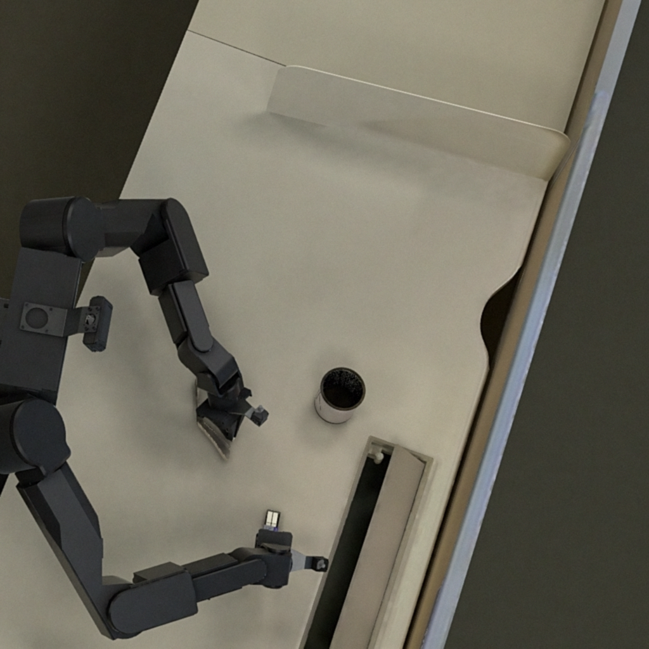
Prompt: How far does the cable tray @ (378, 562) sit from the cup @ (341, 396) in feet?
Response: Around 1.2 feet.

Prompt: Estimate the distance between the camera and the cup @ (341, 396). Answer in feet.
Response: Around 15.0 feet.

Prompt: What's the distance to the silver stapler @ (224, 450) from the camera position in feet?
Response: Around 14.7 feet.

